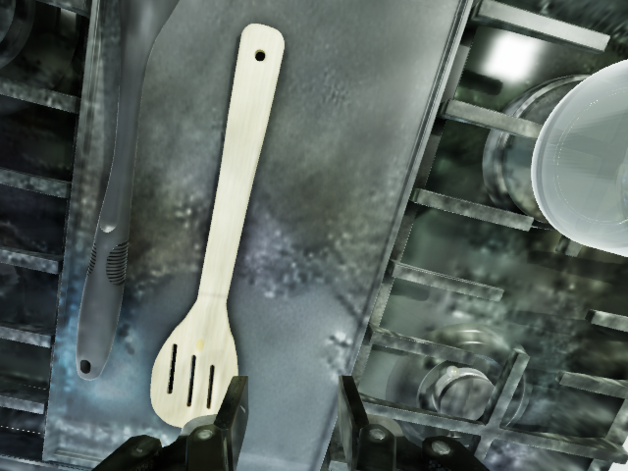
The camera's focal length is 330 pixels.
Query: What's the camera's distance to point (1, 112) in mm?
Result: approx. 243mm
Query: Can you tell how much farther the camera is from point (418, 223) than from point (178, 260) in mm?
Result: approx. 57mm
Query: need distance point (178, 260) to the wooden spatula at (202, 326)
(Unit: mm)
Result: approx. 52mm
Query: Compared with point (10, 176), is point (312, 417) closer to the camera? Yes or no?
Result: no
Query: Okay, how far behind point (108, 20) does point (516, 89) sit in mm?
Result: approx. 76mm
